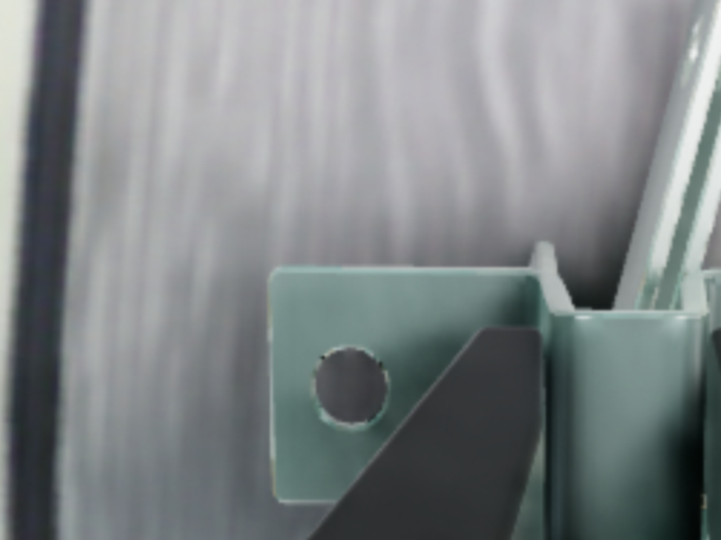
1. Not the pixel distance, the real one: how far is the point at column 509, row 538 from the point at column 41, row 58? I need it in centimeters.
Just about 7.3 cm.
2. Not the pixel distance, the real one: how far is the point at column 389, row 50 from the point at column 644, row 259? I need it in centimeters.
Just about 2.8 cm.
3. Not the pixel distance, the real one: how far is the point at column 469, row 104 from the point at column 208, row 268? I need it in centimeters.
Just about 2.5 cm.
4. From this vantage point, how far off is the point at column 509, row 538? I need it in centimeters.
Approximately 9.2 cm.
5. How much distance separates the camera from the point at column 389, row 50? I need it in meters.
It's roughly 0.147 m from the lens.
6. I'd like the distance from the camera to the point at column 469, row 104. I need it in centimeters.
Roughly 14.7 cm from the viewpoint.
